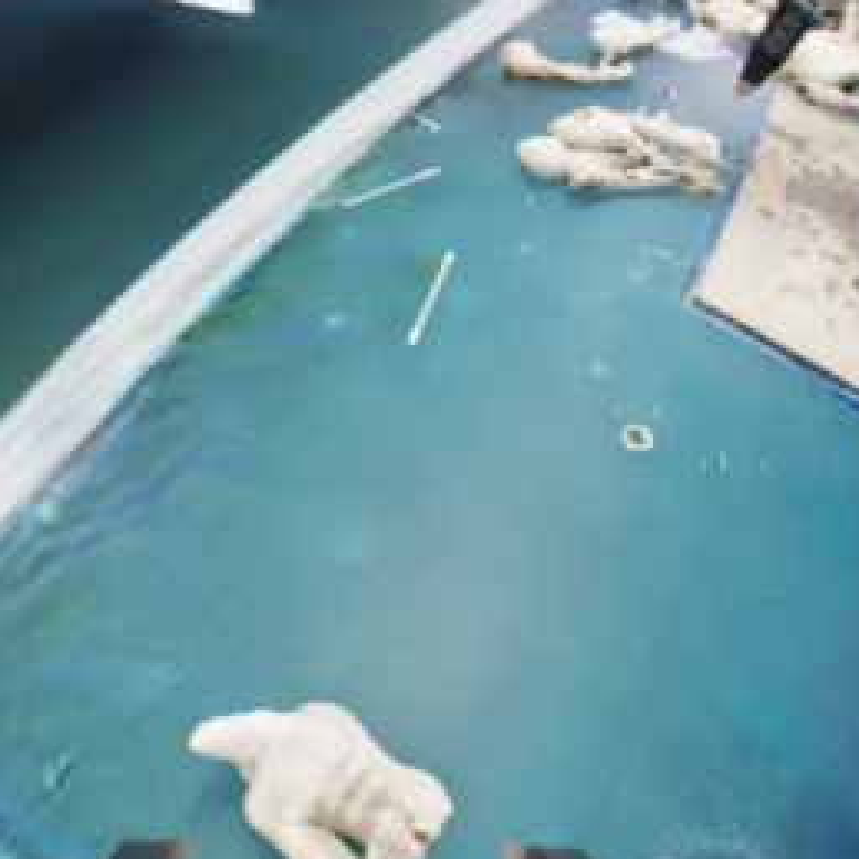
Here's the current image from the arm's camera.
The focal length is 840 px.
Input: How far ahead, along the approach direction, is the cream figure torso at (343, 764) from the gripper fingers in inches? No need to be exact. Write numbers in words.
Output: One inch.
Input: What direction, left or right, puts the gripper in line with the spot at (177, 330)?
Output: Left.
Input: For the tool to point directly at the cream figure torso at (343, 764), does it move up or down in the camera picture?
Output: Up.
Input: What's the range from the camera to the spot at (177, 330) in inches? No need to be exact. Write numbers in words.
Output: Fifteen inches.
